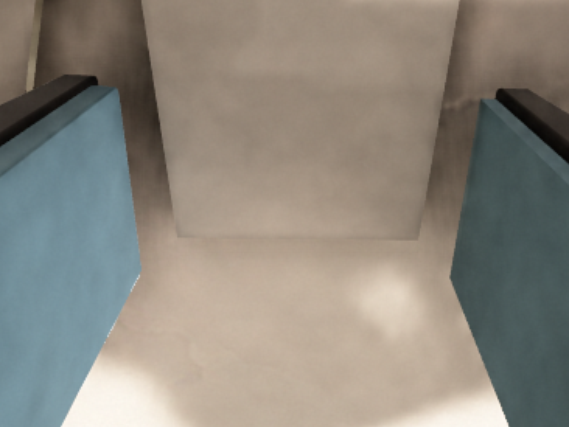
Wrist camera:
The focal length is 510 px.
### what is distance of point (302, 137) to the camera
6.6 cm.

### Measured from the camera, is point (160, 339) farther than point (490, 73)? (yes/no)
Yes.

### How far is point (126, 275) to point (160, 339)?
3.2 cm.

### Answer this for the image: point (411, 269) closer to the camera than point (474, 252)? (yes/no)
No.

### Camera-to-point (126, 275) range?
7.2 cm.

